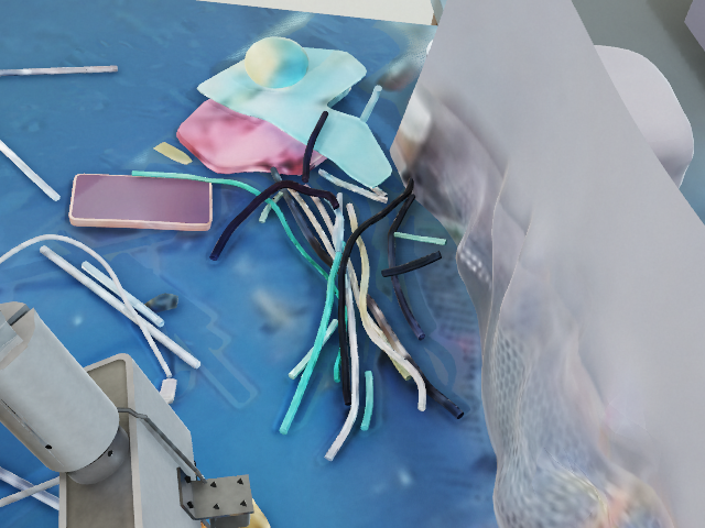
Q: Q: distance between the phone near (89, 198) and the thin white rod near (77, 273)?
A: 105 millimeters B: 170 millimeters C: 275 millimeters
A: A
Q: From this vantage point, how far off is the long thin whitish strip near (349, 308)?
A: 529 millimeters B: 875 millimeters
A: B
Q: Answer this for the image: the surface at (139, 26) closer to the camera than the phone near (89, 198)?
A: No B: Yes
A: A
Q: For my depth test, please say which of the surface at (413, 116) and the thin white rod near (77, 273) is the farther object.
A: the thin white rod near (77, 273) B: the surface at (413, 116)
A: B
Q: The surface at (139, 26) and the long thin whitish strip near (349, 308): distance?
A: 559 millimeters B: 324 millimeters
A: A
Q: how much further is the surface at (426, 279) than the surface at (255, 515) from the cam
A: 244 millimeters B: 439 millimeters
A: A
